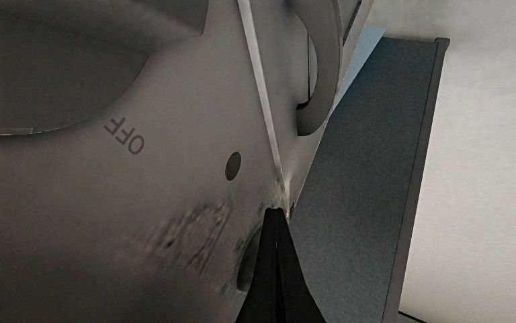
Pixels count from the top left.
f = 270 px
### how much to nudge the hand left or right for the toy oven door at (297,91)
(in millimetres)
18 to the right

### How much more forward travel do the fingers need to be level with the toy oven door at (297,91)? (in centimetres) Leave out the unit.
9.2

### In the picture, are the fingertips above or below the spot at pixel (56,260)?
above

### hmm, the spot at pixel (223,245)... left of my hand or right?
left

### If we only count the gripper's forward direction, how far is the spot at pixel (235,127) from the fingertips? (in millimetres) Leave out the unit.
30

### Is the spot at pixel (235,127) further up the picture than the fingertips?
yes

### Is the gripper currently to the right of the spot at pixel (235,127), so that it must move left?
yes

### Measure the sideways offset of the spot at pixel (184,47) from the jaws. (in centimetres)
2.5 to the left

